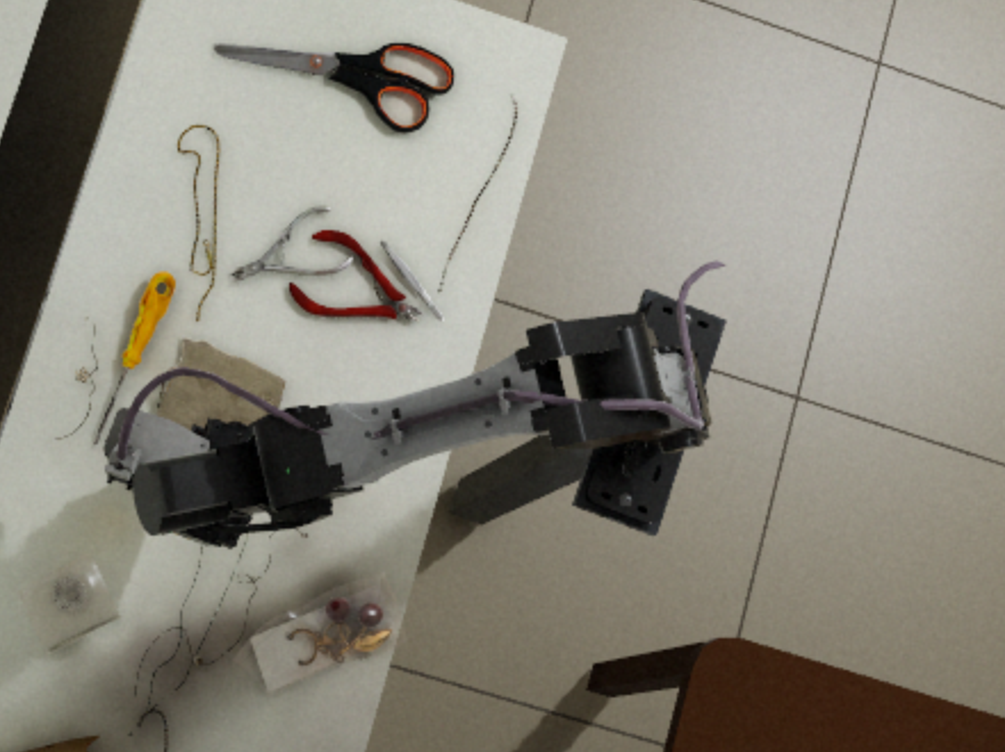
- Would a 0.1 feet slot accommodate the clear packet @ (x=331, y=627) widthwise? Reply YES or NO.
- NO
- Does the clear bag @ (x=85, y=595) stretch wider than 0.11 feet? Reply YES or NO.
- YES
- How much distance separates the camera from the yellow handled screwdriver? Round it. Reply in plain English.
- Estimated at 7 feet.
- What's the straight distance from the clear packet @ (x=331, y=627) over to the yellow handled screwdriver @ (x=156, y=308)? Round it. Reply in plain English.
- 1 foot or so.
